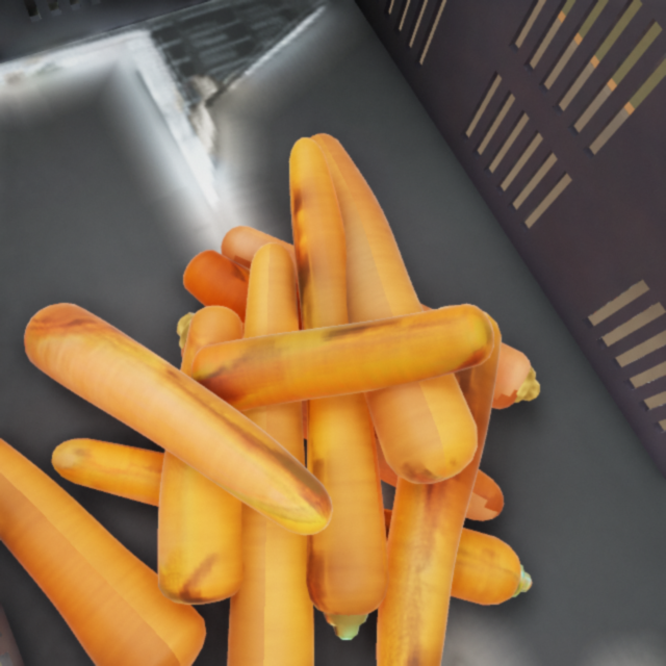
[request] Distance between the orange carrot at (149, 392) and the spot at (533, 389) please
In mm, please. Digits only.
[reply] 201
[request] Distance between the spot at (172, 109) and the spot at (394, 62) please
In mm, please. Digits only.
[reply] 152
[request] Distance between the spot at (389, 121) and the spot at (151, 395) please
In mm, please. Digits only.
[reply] 256
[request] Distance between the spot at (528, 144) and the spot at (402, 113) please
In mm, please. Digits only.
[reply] 103
